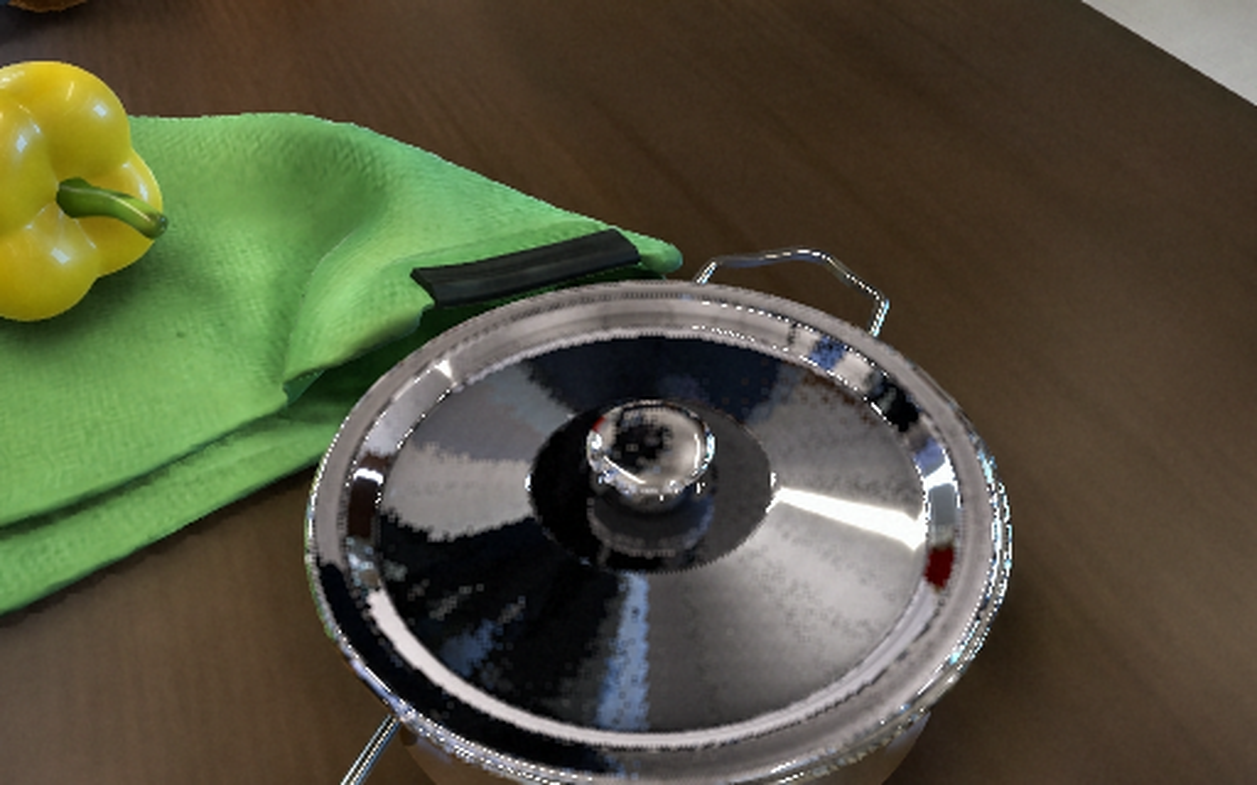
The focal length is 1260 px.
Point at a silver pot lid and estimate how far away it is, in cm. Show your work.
Position in the image: (578, 486)
Edge pixels: (304, 532), (1001, 532)
Apparent span = 1001 − 304 = 697 px
Real span ≈ 9.6 cm
Depth = focal length × real span / apparent span = 1260 × 9.6 / 697 = 17.4 cm
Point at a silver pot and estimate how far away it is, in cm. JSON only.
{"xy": [853, 766], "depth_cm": 16.2}
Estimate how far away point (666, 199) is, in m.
0.295
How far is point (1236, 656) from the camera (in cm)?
19.5
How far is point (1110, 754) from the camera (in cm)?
18.2
